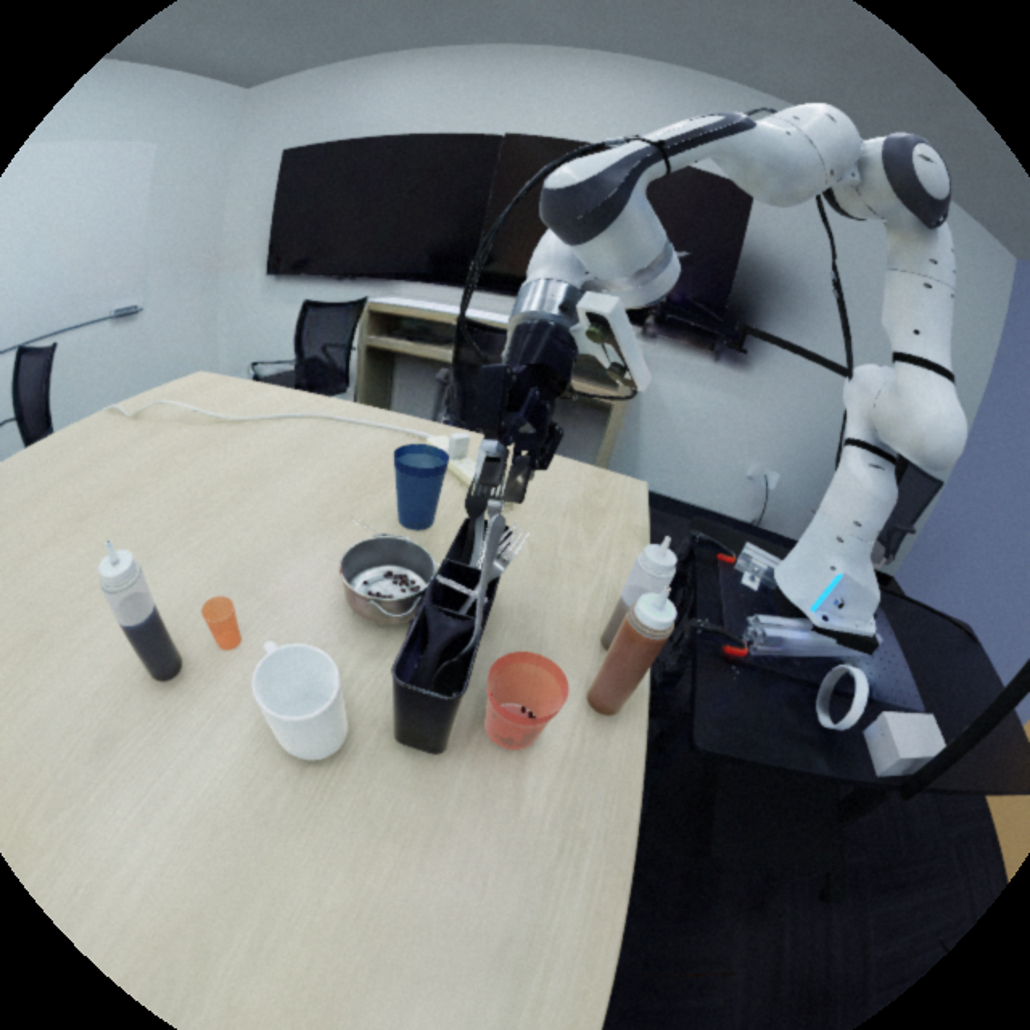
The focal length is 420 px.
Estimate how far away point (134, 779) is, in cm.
22.6
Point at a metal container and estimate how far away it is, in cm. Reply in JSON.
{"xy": [364, 552], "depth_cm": 53.8}
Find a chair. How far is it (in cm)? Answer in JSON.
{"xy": [319, 359], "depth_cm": 193.2}
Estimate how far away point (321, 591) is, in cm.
50.6
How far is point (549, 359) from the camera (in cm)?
38.5
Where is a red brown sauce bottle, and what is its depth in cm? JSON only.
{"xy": [613, 676], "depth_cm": 40.0}
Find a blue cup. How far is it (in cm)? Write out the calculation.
Location: (433, 461)
Endpoints: (421, 444), (421, 529)
Size in pixels = 529 - 444 = 85 px
True size: about 13.6 cm
Distance from the camera = focal length * true size / size in pixels = 420 * 13.6 / 85 = 67.2 cm
